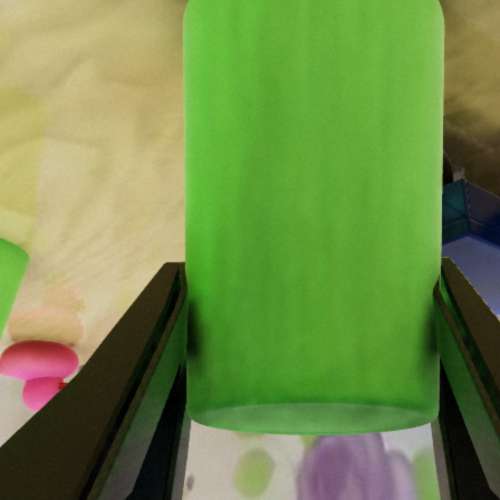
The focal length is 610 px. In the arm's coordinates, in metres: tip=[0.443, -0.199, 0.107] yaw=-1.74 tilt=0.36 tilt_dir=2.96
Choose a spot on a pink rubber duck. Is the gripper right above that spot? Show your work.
Pink rubber duck: at (40, 384)
Spot straight below the gripper: (314, 22)
Gap right in the image ≈ -0.196 m
Gap up in the image ≈ -0.343 m
Image right, in the arm's axes = (cos(yaw), sin(yaw)) = (cos(-1.74), sin(-1.74)) = (-0.168, -0.986)
Image up, in the arm's axes = (-sin(yaw), cos(yaw)) = (0.986, -0.168)
Move = gap right * image right + gap up * image up = -0.196 * (-0.168, -0.986) + (-0.343) * (0.986, -0.168) = (-0.305, 0.251) m
Goal = tip + move = (0.443, -0.199) + (-0.305, 0.251) = (0.138, 0.052) m
Length of the move = sqrt((-0.305)^2 + 0.251^2) = 0.395 m
Lined up (within 0.02 m)? 0.395 >= 0.02, so no
